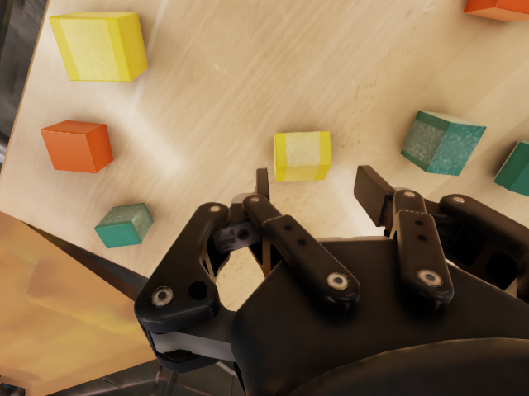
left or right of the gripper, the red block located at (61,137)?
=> left
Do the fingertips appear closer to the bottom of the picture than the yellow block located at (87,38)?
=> yes
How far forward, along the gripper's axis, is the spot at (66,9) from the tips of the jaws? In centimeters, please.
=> about 5.8 centimeters
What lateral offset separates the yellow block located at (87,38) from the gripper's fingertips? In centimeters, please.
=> left 13.3 centimeters
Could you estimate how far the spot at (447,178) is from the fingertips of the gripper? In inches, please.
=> about 6.1 inches
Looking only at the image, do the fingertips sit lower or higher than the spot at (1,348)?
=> higher
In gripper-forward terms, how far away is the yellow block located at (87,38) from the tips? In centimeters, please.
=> about 2.5 centimeters
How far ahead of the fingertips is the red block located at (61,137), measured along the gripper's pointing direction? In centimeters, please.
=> about 3.0 centimeters
